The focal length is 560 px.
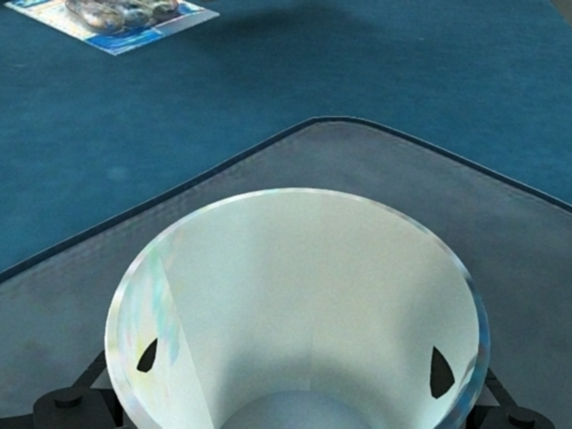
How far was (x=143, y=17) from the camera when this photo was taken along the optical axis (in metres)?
0.509

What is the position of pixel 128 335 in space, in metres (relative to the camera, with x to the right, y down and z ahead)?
(-0.034, 0.026, 0.121)

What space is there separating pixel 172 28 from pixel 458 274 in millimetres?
453

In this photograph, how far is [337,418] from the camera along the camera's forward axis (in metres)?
0.185

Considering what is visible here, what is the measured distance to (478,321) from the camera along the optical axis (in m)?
0.115

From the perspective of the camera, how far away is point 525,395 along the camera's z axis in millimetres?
226

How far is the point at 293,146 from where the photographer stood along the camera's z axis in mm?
364

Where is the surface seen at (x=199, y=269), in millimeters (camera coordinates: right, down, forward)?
(-23, 15, 149)

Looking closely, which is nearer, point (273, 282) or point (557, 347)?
point (273, 282)

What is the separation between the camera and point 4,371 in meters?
0.232

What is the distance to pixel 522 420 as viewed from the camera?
0.331ft

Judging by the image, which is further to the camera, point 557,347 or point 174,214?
point 174,214

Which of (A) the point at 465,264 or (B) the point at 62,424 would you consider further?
(A) the point at 465,264

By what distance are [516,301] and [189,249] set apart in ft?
0.607

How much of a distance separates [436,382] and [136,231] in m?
0.202

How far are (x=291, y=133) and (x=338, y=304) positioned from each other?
223 millimetres

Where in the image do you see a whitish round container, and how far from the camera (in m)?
(278,310), 0.172 m

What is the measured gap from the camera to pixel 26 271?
27.4 cm
